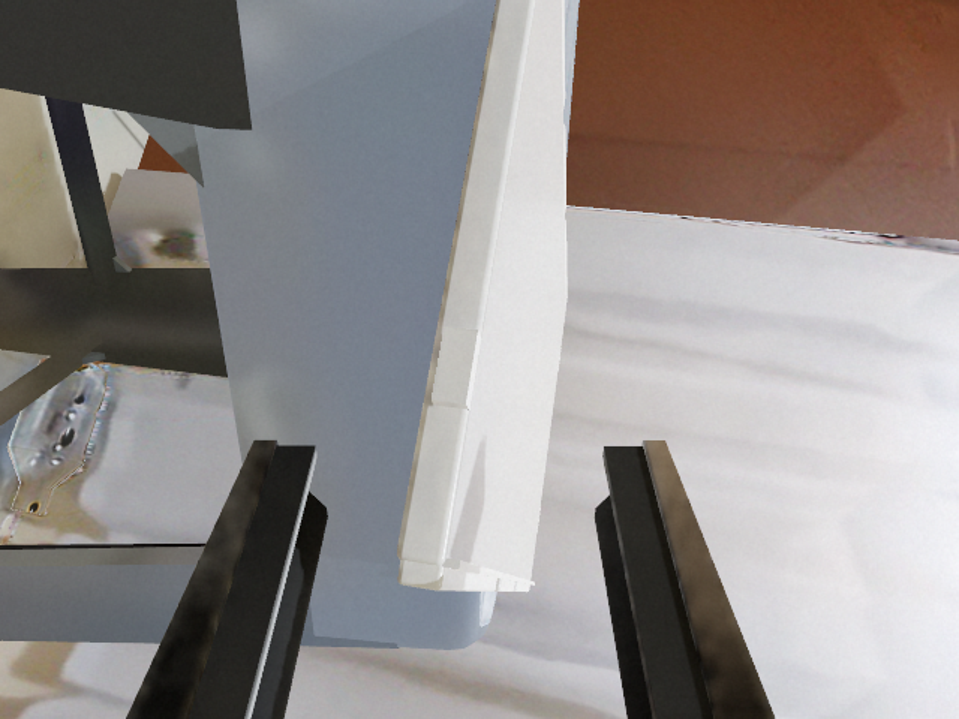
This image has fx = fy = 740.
Q: Gripper needs to go left or right to reach point (508, 18)?
A: right
Q: Is the fingertip distance to point (312, 391) shorter than 10 centimeters? True or false?
A: True.
Q: Does the extended centerline of the gripper come within 5 centimeters of point (177, 35)? True or false?
A: False.
Q: How far does the hand have to reach forward to get level with point (177, 35)? (in centimetres)
A: 7.8
